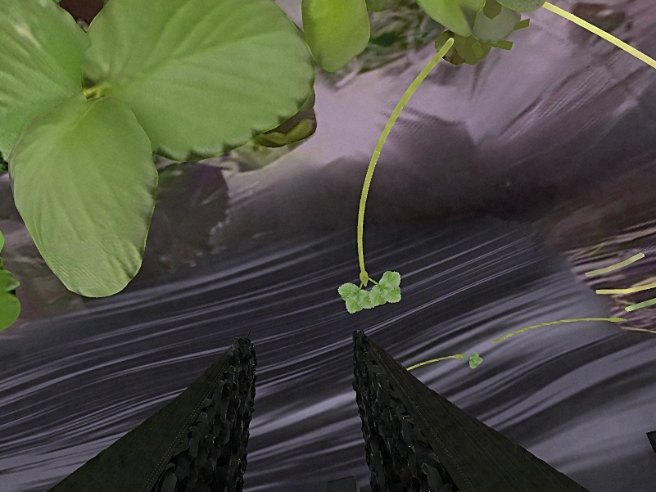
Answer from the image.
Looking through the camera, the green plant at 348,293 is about 24cm away.
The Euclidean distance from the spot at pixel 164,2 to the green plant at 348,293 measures 20cm.
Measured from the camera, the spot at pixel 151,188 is 10cm away.
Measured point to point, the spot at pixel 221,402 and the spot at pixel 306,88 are 11cm apart.
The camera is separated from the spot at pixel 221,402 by 6cm.
